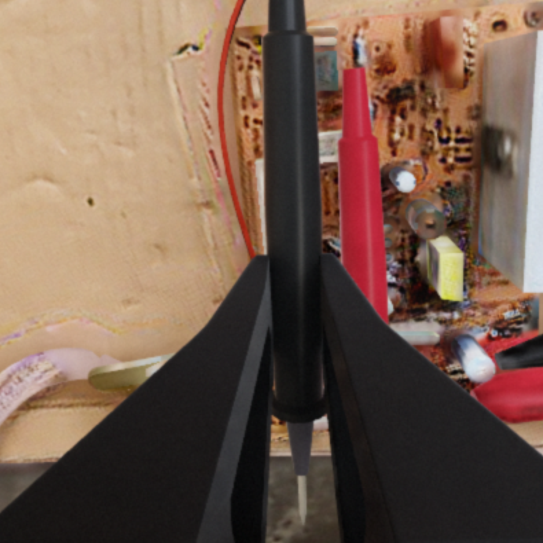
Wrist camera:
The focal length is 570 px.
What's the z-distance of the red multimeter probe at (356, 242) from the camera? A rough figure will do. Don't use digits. Fourteen centimetres.
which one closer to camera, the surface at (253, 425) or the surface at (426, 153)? The surface at (253, 425).
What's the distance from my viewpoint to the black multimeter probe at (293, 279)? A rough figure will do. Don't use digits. Eleven centimetres.
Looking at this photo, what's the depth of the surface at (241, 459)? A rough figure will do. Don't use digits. Ten centimetres.
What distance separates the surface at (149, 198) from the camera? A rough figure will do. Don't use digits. Fifteen centimetres.
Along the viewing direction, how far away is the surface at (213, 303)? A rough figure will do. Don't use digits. Sixteen centimetres.
